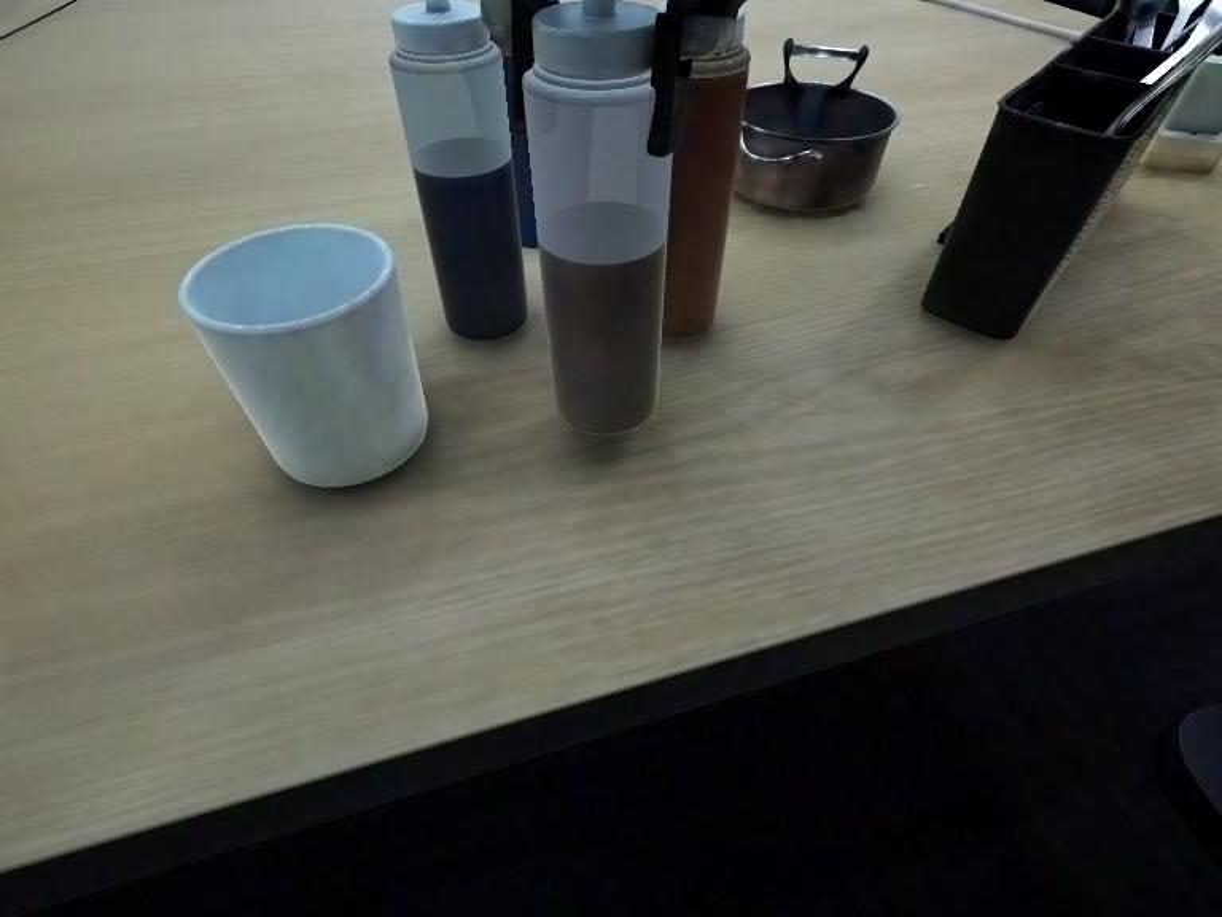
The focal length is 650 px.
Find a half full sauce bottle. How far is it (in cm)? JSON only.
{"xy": [607, 368], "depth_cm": 25.9}
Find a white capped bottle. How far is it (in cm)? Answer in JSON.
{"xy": [459, 115], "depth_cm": 28.1}
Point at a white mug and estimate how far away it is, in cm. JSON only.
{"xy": [325, 394], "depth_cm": 25.1}
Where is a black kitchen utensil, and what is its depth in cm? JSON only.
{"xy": [805, 126], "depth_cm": 48.3}
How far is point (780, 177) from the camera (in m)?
0.456
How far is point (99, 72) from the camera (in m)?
0.716
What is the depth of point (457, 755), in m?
0.227
